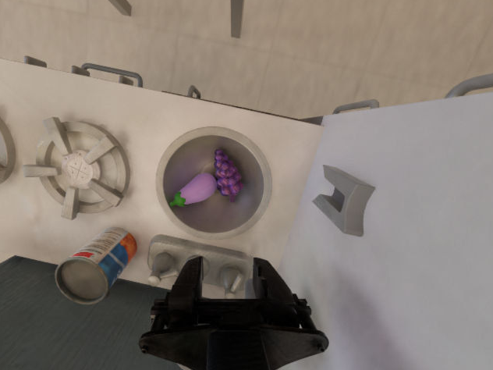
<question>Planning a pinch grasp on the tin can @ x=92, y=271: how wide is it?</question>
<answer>6.2 cm.</answer>
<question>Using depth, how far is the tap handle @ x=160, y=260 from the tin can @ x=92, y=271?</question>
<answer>8.1 cm.</answer>
